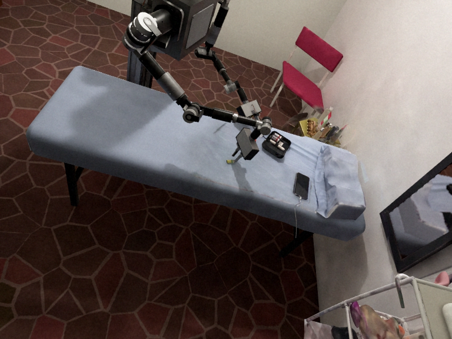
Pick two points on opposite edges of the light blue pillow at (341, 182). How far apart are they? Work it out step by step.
Real size ~ 25.7 cm
Opposite edges: (314, 184), (359, 182)
Size in pixels = sqrt((359 - 314)**2 + (184 - 182)**2) = 45 px
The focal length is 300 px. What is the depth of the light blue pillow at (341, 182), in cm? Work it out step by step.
Distance from the camera = focal length * real size / size in pixels = 300 * 25.7 / 45 = 171.3 cm
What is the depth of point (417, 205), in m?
1.495
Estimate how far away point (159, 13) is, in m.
1.296
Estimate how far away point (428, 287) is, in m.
1.060
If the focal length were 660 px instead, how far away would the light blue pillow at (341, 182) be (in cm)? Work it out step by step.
Distance from the camera = focal length * real size / size in pixels = 660 * 25.7 / 45 = 376.9 cm
